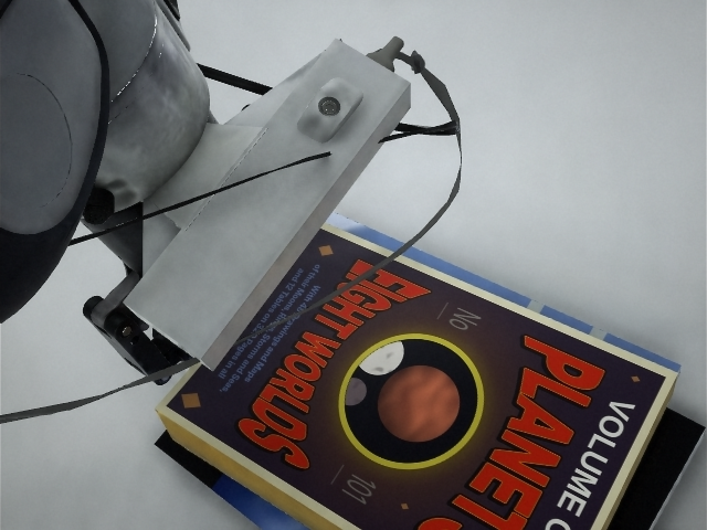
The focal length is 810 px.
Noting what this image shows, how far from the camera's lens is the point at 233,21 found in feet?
2.01

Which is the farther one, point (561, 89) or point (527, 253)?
point (561, 89)

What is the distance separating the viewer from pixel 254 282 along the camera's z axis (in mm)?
290

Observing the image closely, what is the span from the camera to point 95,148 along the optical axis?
0.23 metres

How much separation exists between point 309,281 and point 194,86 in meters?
0.13

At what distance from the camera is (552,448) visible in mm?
335

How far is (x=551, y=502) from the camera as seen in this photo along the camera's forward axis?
324 mm

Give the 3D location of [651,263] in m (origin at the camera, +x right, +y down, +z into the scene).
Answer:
(0.155, -0.001, 0.423)

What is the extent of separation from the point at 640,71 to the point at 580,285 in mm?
147

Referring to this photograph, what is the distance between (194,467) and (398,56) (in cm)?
23.0

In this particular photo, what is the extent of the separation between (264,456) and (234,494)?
2.33 inches

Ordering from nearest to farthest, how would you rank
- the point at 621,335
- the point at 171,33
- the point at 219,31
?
1. the point at 171,33
2. the point at 621,335
3. the point at 219,31

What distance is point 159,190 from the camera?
0.32 m

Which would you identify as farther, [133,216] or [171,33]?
[133,216]

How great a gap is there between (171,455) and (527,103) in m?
0.29

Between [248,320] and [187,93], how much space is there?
9.0 centimetres

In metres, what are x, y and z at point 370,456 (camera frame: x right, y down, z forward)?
(0.007, 0.083, 0.351)

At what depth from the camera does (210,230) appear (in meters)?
0.29

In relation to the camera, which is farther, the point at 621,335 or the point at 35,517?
the point at 35,517

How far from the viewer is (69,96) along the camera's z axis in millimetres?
217

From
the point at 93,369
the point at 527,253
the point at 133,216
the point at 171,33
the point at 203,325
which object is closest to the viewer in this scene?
the point at 203,325

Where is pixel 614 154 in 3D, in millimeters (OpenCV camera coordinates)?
(148, -63, 461)

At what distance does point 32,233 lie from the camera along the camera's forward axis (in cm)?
20.4
